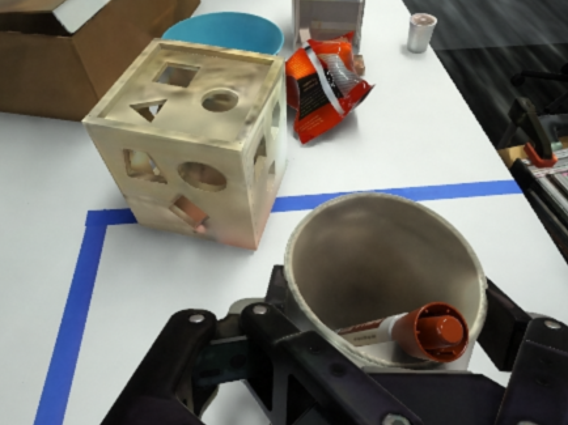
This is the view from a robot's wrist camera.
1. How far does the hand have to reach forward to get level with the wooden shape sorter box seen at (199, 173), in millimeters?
About 311 millimeters
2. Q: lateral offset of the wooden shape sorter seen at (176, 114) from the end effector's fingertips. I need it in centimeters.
14.6 centimeters to the left
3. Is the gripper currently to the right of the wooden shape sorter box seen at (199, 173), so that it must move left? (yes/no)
Yes
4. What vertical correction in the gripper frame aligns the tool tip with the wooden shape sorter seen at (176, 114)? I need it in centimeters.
6.9 centimeters up
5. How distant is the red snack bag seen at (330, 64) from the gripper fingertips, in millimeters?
About 411 millimeters
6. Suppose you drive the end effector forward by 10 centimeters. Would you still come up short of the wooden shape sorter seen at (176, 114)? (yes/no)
Yes
